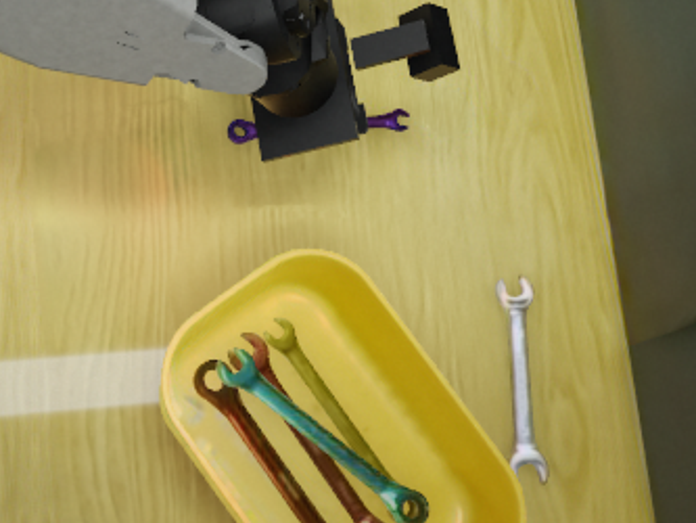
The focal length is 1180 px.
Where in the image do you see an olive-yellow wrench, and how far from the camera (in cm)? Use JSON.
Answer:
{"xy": [335, 413], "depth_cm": 82.2}

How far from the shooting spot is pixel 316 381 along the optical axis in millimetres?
823

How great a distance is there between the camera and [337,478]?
31.90 inches

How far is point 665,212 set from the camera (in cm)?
87.5

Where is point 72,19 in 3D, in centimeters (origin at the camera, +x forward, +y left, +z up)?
(57.4, 13.8, 12.1)

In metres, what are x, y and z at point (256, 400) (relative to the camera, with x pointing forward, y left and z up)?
(0.810, 0.063, -0.095)

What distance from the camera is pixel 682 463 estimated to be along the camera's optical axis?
33.61 inches

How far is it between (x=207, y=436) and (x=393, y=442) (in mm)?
132

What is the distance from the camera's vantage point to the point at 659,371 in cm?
87.5

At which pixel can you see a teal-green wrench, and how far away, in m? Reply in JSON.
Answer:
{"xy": [389, 494], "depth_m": 0.811}

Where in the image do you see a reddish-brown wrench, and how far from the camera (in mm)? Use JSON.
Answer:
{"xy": [224, 402], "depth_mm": 795}

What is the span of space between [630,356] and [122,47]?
0.495 metres

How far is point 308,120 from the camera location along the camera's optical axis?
75.5cm

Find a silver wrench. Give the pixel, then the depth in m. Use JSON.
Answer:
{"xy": [521, 381], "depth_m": 0.875}

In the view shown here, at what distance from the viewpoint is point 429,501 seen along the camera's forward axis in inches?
32.84

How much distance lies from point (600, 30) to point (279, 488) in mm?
464

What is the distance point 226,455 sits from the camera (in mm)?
796
